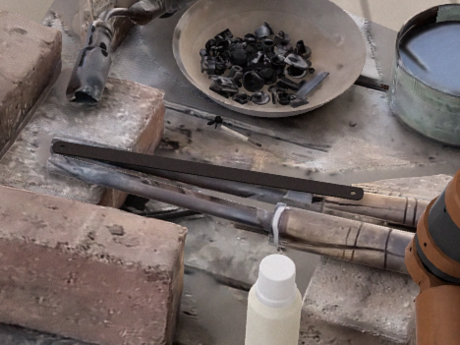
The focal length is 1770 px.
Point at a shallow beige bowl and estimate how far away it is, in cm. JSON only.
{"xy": [331, 54], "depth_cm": 191.6}
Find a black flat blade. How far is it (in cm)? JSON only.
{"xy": [135, 161], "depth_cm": 165.1}
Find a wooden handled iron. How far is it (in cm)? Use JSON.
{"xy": [310, 239], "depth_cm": 159.1}
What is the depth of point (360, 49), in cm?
189.1
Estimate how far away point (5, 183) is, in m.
1.663
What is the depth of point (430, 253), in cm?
138.7
